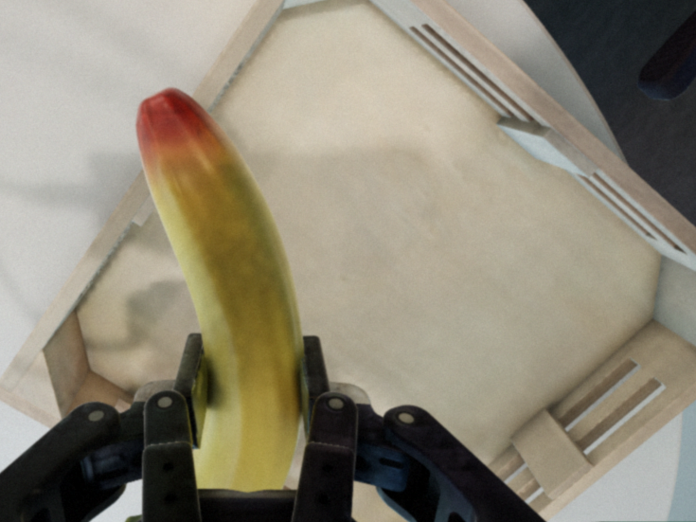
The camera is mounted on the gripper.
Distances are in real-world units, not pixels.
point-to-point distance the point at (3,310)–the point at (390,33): 27.0 centimetres
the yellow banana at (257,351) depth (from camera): 16.0 centimetres
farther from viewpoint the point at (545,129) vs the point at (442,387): The point at (442,387)
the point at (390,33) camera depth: 26.3 centimetres
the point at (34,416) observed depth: 25.6 centimetres
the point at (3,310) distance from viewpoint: 28.7 centimetres
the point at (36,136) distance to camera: 25.5 centimetres
